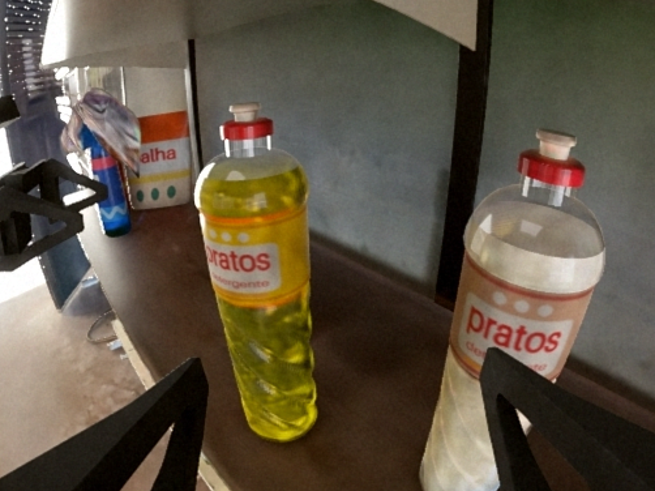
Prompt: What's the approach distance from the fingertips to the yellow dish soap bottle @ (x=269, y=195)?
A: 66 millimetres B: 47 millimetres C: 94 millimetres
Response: C

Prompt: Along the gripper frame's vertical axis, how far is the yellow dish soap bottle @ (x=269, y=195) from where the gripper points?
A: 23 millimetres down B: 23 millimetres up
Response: B

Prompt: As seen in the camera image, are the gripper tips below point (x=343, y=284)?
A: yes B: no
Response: A

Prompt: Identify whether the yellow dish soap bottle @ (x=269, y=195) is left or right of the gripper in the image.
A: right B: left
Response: B

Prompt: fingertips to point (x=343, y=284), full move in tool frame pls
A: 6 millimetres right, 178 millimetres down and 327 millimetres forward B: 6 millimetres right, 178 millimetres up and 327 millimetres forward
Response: A

